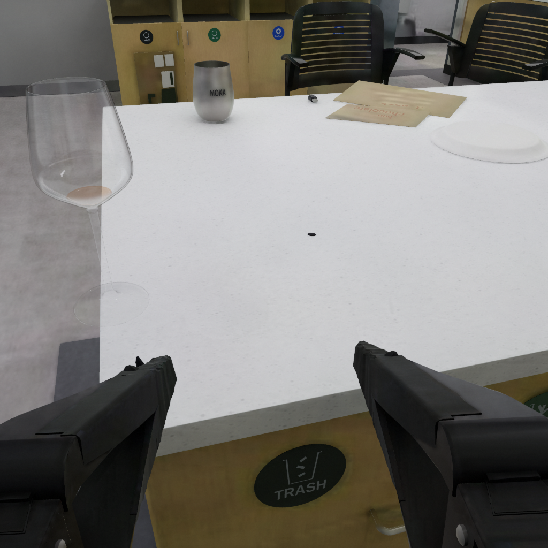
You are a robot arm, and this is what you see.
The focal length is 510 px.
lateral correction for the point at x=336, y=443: 2.9 inches right.
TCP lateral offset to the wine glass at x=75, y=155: 6.0 inches left.
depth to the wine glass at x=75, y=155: 16.2 inches.
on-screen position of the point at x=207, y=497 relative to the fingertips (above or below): Below.
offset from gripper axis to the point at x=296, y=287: 1.4 inches right, 6.0 inches down.
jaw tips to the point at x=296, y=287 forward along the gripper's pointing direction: 14.5 inches.
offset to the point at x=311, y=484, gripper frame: 1.9 inches right, 13.2 inches down, 10.1 inches forward.
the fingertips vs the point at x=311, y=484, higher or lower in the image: Higher.
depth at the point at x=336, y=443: 20.5 inches.
